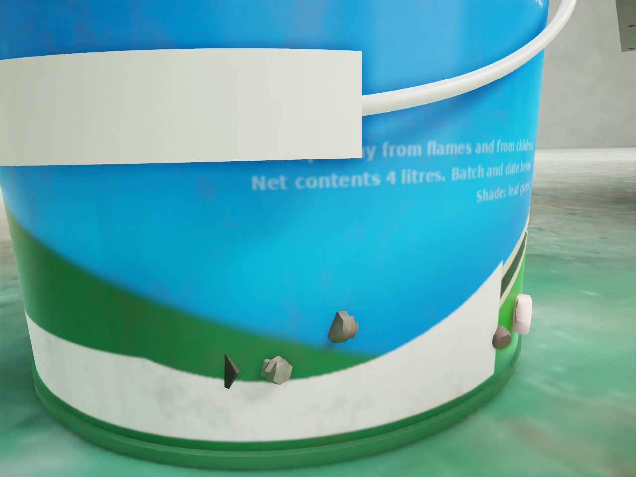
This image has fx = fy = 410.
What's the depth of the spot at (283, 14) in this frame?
The spot at (283, 14) sits 2.8 inches from the camera.
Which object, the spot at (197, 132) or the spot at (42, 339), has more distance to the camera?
Measured from the camera, the farther of the spot at (197, 132) and the spot at (42, 339) is the spot at (42, 339).
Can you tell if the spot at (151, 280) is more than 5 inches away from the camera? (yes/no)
No
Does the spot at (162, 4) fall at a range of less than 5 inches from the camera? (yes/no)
Yes
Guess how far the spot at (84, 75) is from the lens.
The range from the camera to the spot at (84, 75) is 2.5 inches.
